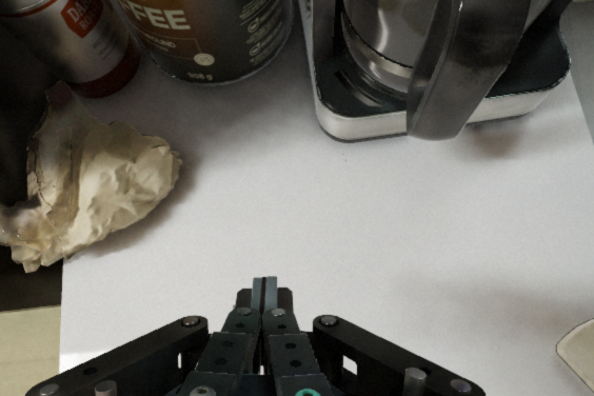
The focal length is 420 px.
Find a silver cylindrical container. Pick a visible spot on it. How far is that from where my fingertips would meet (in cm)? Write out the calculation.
Where the fingertips would meet: at (264, 296), depth ≈ 20.1 cm
Silver cylindrical container: at (72, 30), depth ≈ 33.9 cm
Forward = object depth − fingertip depth = 33.9 − 20.1 = 13.8 cm
Right of the fingertips ≈ -15.9 cm
Down from the fingertips ≈ -18.7 cm
Total distance = √(forward² + right² + down²) = √(13.8² + (-15.9)² + (-18.7)²) = 28.2 cm
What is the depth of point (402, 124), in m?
0.36
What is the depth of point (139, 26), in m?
0.36
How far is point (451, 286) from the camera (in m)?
0.35
